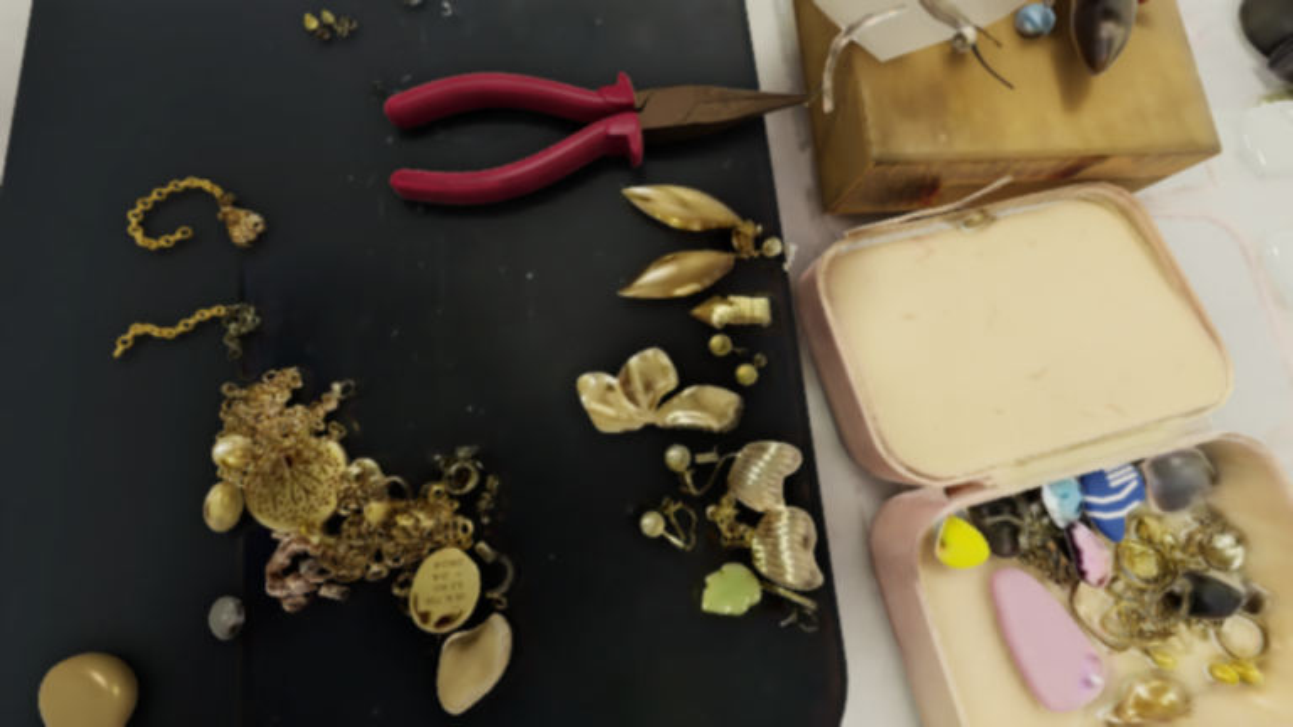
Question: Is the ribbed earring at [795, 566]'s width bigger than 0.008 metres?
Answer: yes

